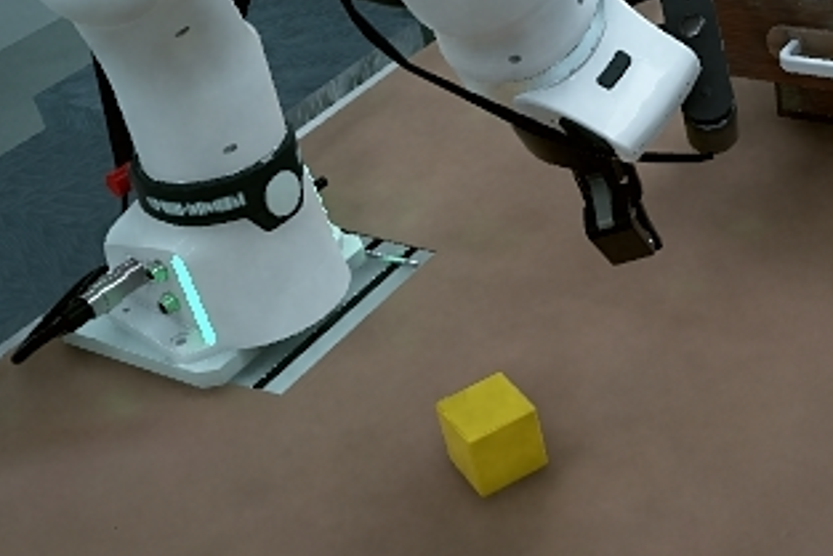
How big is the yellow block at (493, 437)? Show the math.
Actual size ≈ 6.9 cm
Edge pixels: (468, 386), (516, 481)
Apparent size = sqrt((516 - 468)^2 + (481 - 386)^2) = 106 px
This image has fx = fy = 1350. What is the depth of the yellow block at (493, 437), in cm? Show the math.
Distance = focal length * actual size / apparent size = 1350 * 6.9 / 106 = 87.9 cm
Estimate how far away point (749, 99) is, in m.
1.277
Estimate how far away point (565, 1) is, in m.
0.646
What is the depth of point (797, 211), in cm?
110.0
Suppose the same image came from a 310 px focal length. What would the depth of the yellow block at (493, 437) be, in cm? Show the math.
Distance = focal length * actual size / apparent size = 310 * 6.9 / 106 = 20.2 cm
